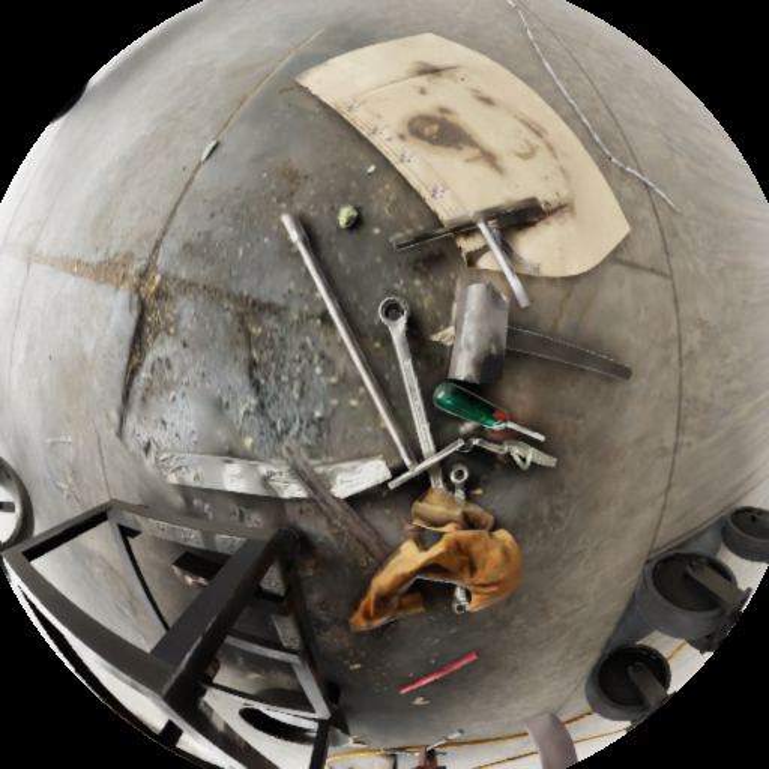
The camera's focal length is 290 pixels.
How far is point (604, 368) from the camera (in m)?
0.263
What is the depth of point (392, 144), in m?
0.263
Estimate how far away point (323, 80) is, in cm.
26.0
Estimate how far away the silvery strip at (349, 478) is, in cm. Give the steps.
Real size ≈ 7.1 cm
Endpoints: (322, 483), (390, 471)
Apparent size = √((390 − 322)² + (483 − 471)²) = 69 px
Distance = focal length × real size ÷ apparent size = 290 × 7.1 ÷ 69 = 29.8 cm
